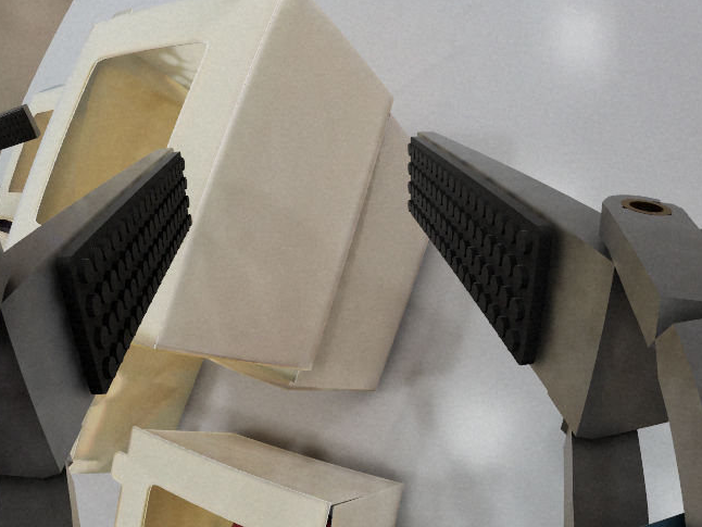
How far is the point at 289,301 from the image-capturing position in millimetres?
201

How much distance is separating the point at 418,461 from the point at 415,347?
65mm

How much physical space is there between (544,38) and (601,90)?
0.054 metres

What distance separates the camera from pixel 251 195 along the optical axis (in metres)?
0.173

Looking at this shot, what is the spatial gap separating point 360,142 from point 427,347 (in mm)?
129

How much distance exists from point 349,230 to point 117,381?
183 millimetres

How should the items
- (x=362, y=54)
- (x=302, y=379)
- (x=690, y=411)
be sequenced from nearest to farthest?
(x=690, y=411), (x=302, y=379), (x=362, y=54)

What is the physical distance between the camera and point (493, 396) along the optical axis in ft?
0.888

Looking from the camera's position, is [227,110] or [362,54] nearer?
[227,110]

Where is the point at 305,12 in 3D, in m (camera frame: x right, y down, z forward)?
(-0.015, -0.091, 0.177)

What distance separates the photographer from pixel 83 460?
0.293m

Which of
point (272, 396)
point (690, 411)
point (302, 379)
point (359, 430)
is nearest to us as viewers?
point (690, 411)

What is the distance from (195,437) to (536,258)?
0.271 metres

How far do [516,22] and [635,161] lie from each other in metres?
0.126

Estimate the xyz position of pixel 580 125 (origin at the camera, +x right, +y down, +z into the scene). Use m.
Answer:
(0.135, -0.080, 0.284)

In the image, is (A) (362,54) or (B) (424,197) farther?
(A) (362,54)

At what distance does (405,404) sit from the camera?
0.292m

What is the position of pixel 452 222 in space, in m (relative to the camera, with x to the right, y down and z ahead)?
(0.019, -0.008, 0.100)

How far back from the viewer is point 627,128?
271mm

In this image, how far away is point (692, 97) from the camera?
255 millimetres

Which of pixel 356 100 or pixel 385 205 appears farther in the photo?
pixel 385 205

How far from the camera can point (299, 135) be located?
187mm

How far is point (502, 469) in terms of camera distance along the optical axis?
0.844ft
